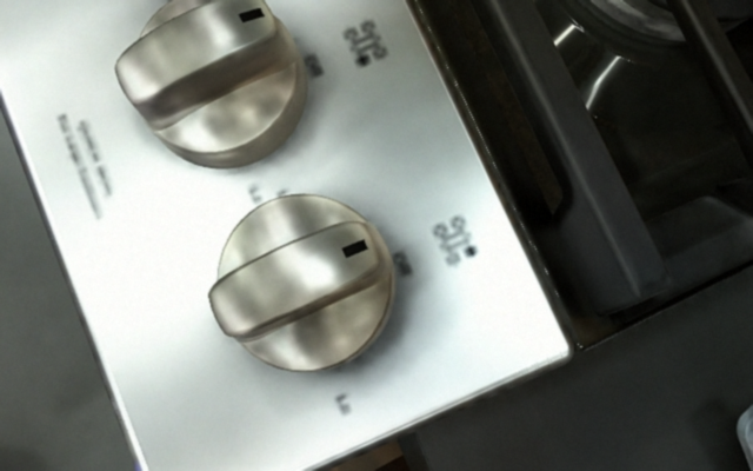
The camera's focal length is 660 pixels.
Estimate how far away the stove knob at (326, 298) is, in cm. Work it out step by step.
Physical span: about 5.0 cm
Edges: (230, 234), (380, 334)
Span in the image = sqrt((380 - 230)^2 + (334 - 234)^2) = 180 px
Distance = focal length * physical span / span in the image = 660 * 5.0 / 180 = 18.3 cm
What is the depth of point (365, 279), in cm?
16.6
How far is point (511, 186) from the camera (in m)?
0.204
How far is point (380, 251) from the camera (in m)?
0.175
